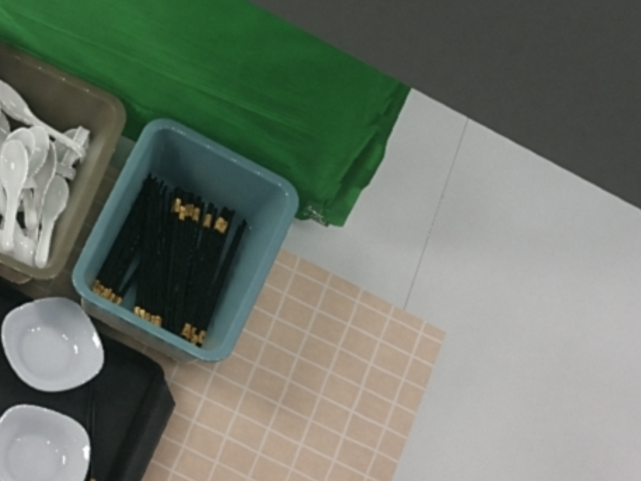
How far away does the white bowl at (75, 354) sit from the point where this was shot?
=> ~4.43m.
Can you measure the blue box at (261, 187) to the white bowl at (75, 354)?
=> ~0.34m.
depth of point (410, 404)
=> ~4.57m.
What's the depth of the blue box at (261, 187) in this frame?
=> ~4.56m.
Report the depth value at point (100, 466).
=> ~4.38m.
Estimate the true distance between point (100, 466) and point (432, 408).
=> ~0.47m.
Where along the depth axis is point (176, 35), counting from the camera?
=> ~4.39m.
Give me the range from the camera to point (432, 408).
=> ~4.58m.
